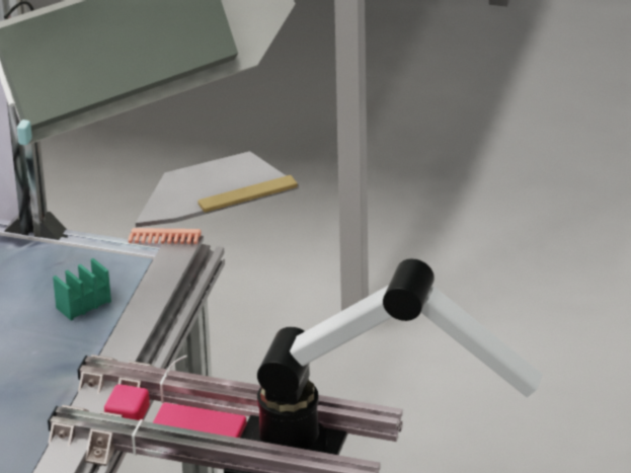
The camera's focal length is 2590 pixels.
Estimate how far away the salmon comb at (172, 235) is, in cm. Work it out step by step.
Physical size ≈ 9.7 cm
Edge pixels: (129, 235), (200, 235)
Apparent size = 200 - 129 = 71 px
Depth = focal length · physical size / apparent size = 2590 · 9.7 / 71 = 353.8 cm
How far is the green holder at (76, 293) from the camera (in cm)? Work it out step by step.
Physical size ≈ 7.7 cm
Edge pixels: (55, 301), (109, 276)
Apparent size = √((109 - 55)² + (301 - 276)²) = 60 px
Depth = focal length · physical size / apparent size = 2590 · 7.7 / 60 = 332.4 cm
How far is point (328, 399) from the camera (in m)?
3.184
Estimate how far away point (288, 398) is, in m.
3.082
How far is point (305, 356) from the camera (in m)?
3.051
